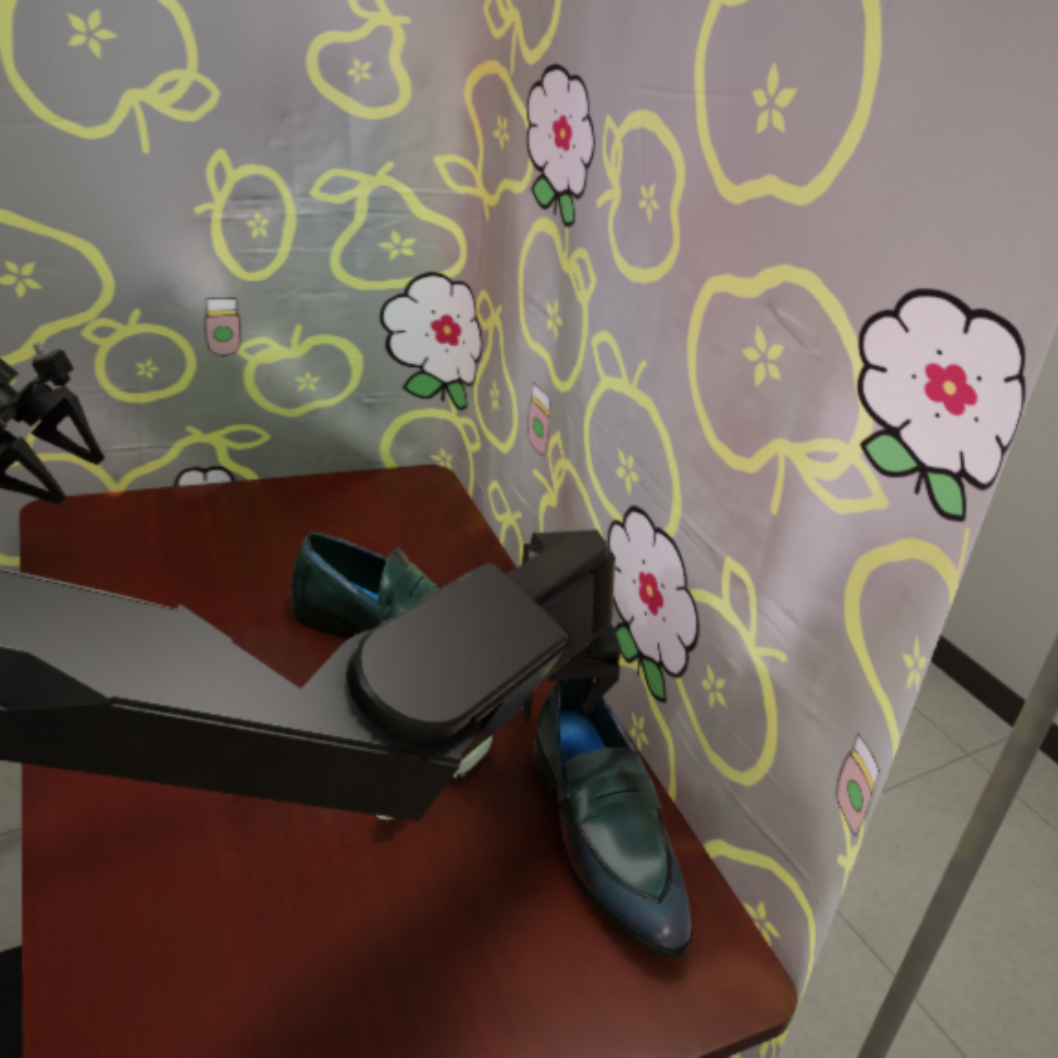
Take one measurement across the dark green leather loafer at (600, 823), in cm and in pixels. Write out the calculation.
Actual size ≈ 10.0 cm
Edges: (562, 835), (660, 805)
Size in the image = sqrt((660 - 562)^2 + (835 - 805)^2) = 102 px
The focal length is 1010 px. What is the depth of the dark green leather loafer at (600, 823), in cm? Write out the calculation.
Distance = focal length * actual size / size in the image = 1010 * 10.0 / 102 = 99.0 cm
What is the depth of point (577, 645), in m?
0.806
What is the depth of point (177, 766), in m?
0.554
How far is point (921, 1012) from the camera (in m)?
1.742
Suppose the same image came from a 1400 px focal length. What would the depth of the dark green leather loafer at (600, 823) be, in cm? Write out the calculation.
Distance = focal length * actual size / size in the image = 1400 * 10.0 / 102 = 137.3 cm
